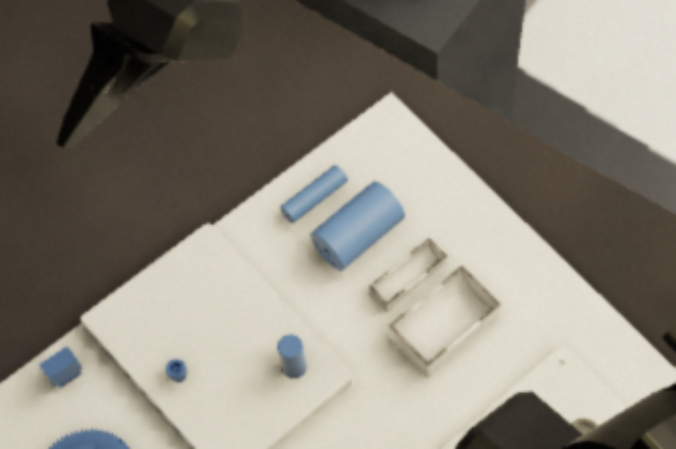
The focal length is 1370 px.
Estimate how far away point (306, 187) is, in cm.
94.3
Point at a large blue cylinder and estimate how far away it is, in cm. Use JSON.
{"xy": [377, 219], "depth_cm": 91.8}
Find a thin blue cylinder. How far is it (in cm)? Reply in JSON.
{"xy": [314, 197], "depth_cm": 94.0}
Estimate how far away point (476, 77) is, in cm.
114.6
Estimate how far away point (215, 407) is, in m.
0.875
